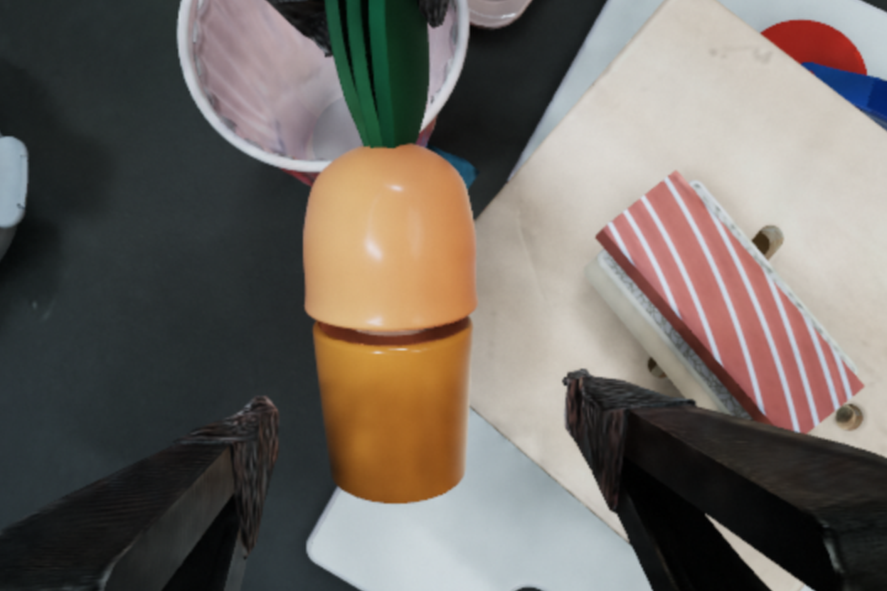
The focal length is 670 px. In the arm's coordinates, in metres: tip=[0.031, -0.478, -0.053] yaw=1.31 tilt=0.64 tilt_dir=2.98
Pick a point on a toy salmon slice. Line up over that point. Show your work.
Toy salmon slice: at (739, 356)
Spot straight below the gripper: (424, 393)
Gap right in the image ≈ 0.084 m
Gap up in the image ≈ 0.005 m
Image right, in the arm's axes = (cos(yaw), sin(yaw)) = (cos(1.31), sin(1.31)) = (0.258, 0.966)
Image up, in the arm's axes = (-sin(yaw), cos(yaw)) = (-0.966, 0.258)
Move = gap right × image right + gap up × image up = 0.084 × (0.258, 0.966) + 0.005 × (-0.966, 0.258) = (0.017, 0.082) m
Goal = tip + move = (0.031, -0.478) + (0.017, 0.082) = (0.048, -0.396) m
Distance to move = √(0.017² + 0.082²) = 0.084 m
Already lined up (within 0.02 m)? 0.084 ≥ 0.02, so no
